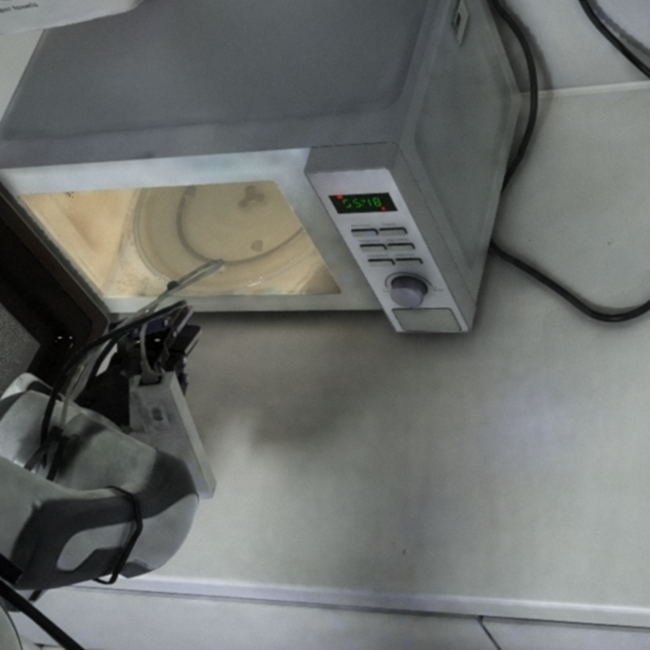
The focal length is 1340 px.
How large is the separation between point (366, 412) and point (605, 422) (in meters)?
0.23

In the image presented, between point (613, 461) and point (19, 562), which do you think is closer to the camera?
point (19, 562)

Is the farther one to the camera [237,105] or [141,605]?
[141,605]

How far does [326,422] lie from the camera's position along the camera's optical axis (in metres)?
1.28

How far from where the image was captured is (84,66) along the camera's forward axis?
131.7cm

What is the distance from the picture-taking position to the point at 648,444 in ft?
3.75

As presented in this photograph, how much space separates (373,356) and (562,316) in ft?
0.62

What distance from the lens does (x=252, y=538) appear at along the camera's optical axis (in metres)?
1.24

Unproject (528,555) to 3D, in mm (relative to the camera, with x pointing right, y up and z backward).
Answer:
(172, -194, -1124)

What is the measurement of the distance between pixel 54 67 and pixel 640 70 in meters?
0.57

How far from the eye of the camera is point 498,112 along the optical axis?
1.33 meters

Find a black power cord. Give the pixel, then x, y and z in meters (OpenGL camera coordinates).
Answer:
[556, 286], at (0.219, 0.036, -1.265)

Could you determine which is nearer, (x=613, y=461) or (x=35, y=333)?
(x=613, y=461)

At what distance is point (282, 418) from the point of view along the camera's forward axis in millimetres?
1305

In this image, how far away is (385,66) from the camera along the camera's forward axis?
3.788ft

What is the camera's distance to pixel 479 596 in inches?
44.05

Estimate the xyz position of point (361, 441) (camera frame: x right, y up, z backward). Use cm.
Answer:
(3.4, -10.9, -125.5)

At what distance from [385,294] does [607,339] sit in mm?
207
